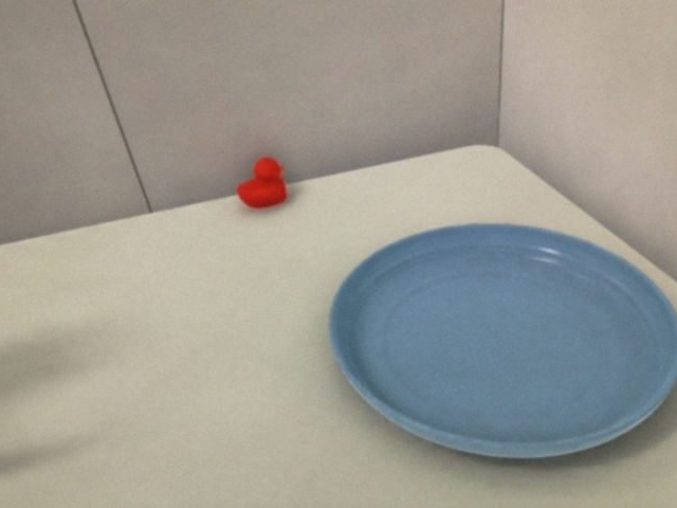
- Estimate depth: the blue plate at (446, 296).
- 371 millimetres
- please estimate depth for the red duck at (266, 171)
- 516 millimetres
- Please tell me the depth of the surface at (533, 115) as seen from the camera.
- 526 millimetres
- Depth-wise, the surface at (230, 381) or the surface at (522, 221): which comes first?
- the surface at (230, 381)
- Is the surface at (549, 253) nearer to the point the photo was taken from than the surface at (207, 257)?
- yes
